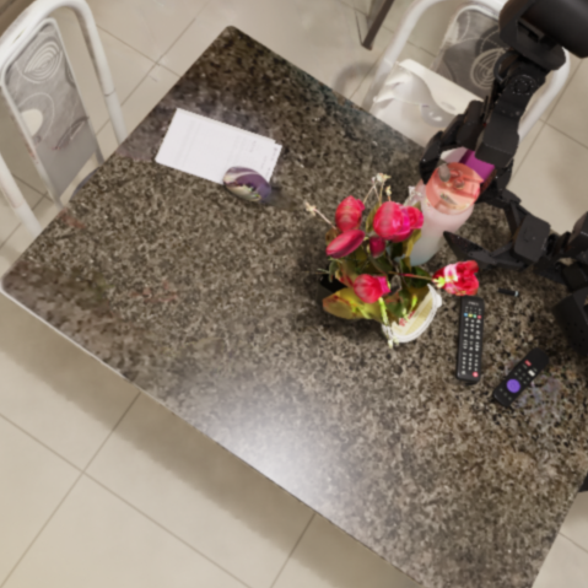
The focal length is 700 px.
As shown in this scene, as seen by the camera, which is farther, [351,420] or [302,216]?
[302,216]

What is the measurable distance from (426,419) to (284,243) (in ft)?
1.37

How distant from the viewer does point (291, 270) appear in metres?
1.33

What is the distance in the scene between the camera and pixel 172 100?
4.606ft

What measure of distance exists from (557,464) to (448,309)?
0.34 m

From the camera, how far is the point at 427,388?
51.12 inches

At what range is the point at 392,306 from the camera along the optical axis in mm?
1115

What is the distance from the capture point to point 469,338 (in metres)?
1.32

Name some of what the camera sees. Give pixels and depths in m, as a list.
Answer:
- red rose bouquet (367, 281): 1.036 m
- long black remote (465, 327): 1.323 m
- white metal chair (60, 114): 1.345 m
- white paper sheets (216, 141): 1.386 m

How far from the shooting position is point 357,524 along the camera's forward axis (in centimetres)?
120.5

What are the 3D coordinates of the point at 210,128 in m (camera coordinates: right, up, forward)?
(-0.167, 0.330, 1.393)

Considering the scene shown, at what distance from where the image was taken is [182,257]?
1305 millimetres

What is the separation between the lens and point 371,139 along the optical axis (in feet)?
4.73

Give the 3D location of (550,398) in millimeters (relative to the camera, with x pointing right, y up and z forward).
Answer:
(476, -194, 1328)

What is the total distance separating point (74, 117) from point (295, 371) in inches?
26.77

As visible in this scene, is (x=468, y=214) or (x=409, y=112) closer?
(x=468, y=214)

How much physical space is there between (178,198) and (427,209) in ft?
1.56

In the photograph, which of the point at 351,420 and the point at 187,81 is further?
the point at 187,81
